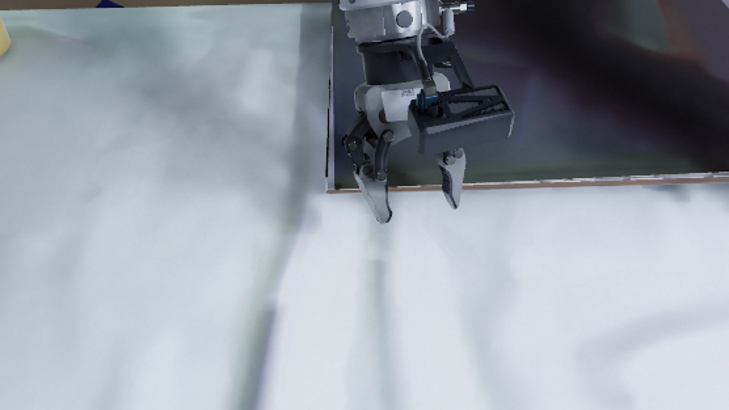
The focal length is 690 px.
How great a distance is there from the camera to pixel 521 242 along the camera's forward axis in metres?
0.638

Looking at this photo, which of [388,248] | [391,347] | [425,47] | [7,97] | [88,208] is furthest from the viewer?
[7,97]

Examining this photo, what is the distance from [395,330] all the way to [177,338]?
0.589 ft

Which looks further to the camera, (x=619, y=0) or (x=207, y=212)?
(x=619, y=0)

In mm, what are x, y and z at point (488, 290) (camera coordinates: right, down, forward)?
(108, 74, 599)

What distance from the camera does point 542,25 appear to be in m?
0.847

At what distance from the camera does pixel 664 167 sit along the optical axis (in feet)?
2.137

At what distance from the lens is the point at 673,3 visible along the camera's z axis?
88.1 centimetres

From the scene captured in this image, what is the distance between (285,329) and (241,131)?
10.96 inches

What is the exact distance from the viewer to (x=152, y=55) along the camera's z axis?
2.916 feet

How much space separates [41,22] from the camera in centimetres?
95.7

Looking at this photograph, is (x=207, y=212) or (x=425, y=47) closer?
(x=425, y=47)

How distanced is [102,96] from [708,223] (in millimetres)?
681

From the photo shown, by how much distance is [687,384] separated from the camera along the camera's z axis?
20.78 inches

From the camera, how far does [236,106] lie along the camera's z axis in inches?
31.64

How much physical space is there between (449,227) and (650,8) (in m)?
0.453

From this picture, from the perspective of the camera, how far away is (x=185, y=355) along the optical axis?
1.833 ft

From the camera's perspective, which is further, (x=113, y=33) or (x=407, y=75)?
(x=113, y=33)

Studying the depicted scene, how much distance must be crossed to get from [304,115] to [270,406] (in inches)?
14.46

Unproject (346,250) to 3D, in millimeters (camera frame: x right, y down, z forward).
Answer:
(-16, 42, 636)

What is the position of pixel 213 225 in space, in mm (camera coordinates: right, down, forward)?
(-146, 20, 664)

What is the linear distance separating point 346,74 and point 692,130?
1.219 feet

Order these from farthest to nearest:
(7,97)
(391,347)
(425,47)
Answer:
(7,97), (391,347), (425,47)
